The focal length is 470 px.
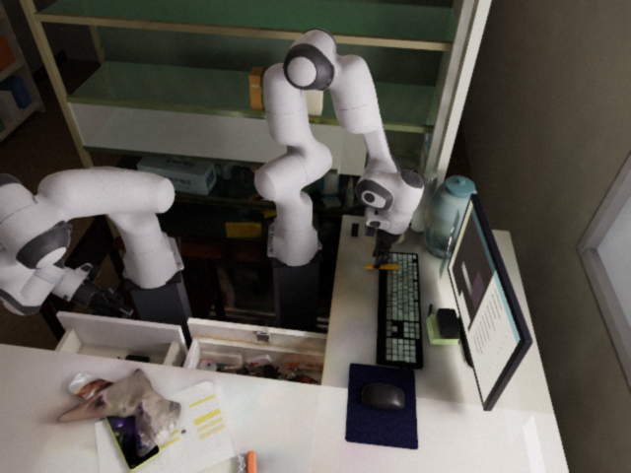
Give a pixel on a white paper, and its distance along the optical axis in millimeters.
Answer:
[204, 407], 1199 millimeters

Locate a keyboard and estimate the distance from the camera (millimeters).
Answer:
(403,334), 1356 millimeters

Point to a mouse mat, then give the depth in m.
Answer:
(379, 433), 1.162 m

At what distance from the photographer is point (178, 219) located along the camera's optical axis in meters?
2.131

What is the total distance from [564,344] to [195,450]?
4.089 ft

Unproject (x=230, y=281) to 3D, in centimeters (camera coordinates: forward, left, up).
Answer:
(240.0, 43.2, -22.7)

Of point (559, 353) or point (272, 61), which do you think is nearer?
point (559, 353)

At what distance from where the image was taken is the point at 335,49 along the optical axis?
3.889ft

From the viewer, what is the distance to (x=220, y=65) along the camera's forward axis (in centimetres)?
184.7

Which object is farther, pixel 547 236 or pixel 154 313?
pixel 547 236

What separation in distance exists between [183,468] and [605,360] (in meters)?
1.181

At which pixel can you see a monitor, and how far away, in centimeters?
[510,340], 100.7 centimeters

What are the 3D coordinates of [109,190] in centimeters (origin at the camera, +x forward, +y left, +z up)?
(111.5, 48.3, 10.8)

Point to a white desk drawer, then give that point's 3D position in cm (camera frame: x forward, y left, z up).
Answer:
(272, 344), at (146.1, 13.2, -33.3)

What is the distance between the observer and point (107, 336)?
1.495 metres

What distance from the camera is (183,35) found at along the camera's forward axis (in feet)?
5.851

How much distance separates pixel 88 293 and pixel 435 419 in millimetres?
1050

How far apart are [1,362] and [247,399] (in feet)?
2.235

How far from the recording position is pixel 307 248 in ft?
5.028

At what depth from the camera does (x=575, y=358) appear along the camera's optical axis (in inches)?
60.49

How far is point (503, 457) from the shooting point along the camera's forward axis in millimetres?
1129

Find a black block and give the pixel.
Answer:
[445, 333]

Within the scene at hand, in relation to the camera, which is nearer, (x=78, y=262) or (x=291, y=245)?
(x=291, y=245)
